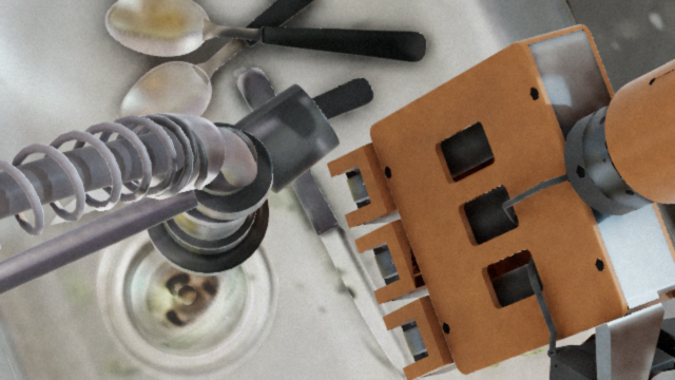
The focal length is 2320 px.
Query: distance from camera to the small knife at (316, 201)? Tell me briefly.
Result: Around 1341 millimeters.
Query: Estimate, in the real 3D scene, the distance from the small knife at (316, 201) to point (558, 225). Tell me briefly.
Result: My estimate is 425 millimeters.
Query: Estimate depth: the tap at (175, 207). Tell me briefly.
Result: 821 millimeters or so.
Query: What's nearer the camera in this picture, point (294, 186) or point (558, 225)? Tell me briefly.
Result: Point (558, 225) is nearer.
Query: Based on this photo, what's the distance between point (392, 116) and the tap at (175, 207)? Tell me briefly.
Result: 203 millimeters
Query: what is distance of point (377, 317) to the camera
Tell me briefly.
Result: The depth is 1341 millimeters.
Query: Tell me the distance from the viewpoint to point (487, 174). Tell me briefly.
Result: I'd say 958 millimeters.
